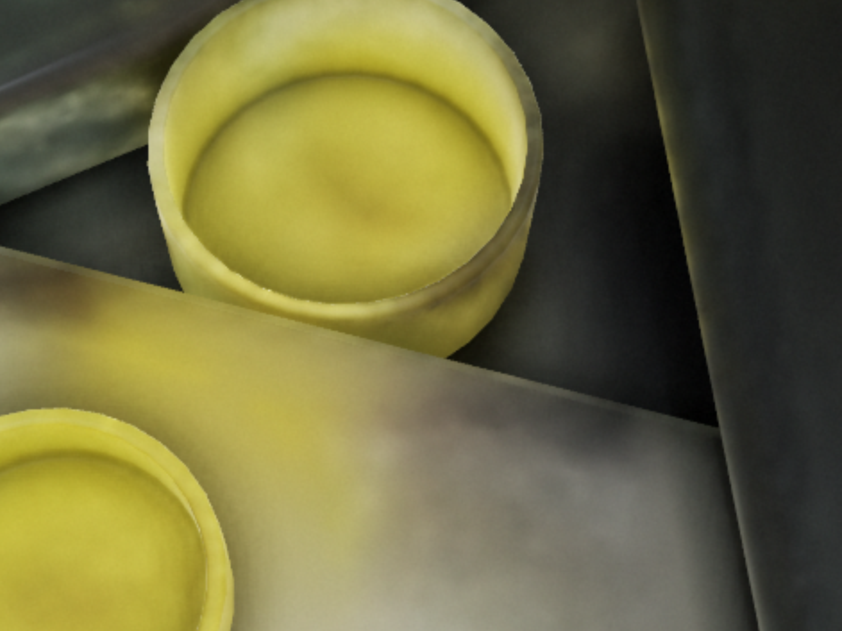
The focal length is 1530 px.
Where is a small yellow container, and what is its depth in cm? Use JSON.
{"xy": [297, 100], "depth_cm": 15.3}
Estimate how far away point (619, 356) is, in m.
0.14
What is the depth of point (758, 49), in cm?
12.1
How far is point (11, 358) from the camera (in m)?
0.13
